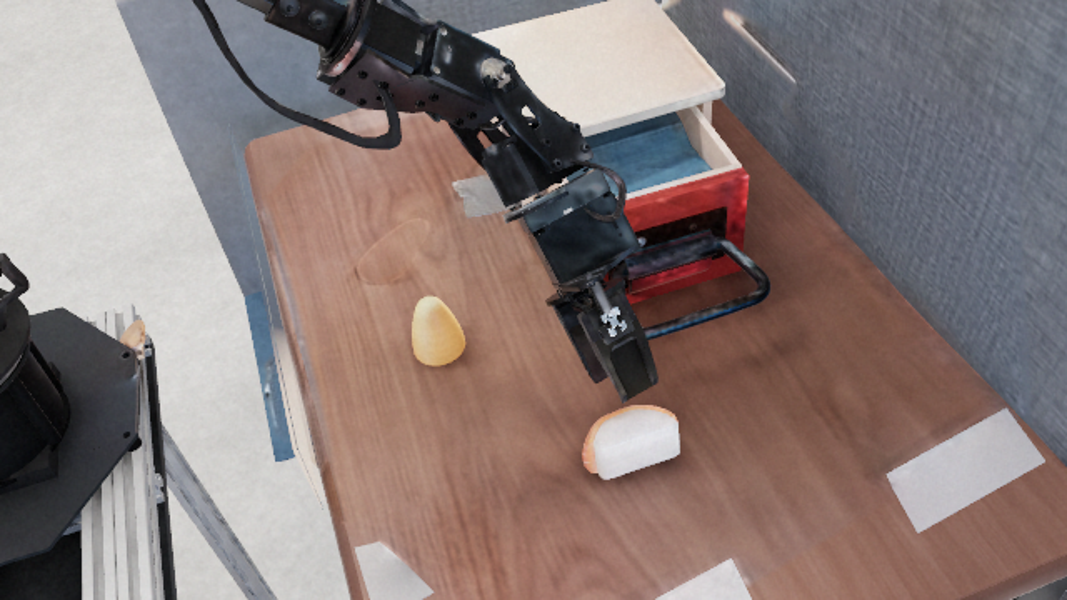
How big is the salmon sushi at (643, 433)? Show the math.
True span: about 5.7 cm
Edge pixels: (581, 455), (678, 422)
Span in the image = sqrt((678 - 581)^2 + (455 - 422)^2) = 102 px
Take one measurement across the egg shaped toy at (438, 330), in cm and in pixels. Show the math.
True span: about 3.2 cm
Edge pixels: (412, 330), (461, 330)
Span in the image = 461 - 412 = 49 px
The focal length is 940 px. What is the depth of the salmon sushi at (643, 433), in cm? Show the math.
Distance = focal length * true span / span in the image = 940 * 5.7 / 102 = 52.5 cm
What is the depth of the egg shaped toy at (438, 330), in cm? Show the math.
Distance = focal length * true span / span in the image = 940 * 3.2 / 49 = 61.4 cm
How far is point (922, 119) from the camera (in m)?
0.552
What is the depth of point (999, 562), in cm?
48.4
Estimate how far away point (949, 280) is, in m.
0.577
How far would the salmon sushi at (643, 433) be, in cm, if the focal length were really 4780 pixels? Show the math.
Distance = focal length * true span / span in the image = 4780 * 5.7 / 102 = 267.1 cm
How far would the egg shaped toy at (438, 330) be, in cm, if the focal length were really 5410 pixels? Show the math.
Distance = focal length * true span / span in the image = 5410 * 3.2 / 49 = 353.3 cm
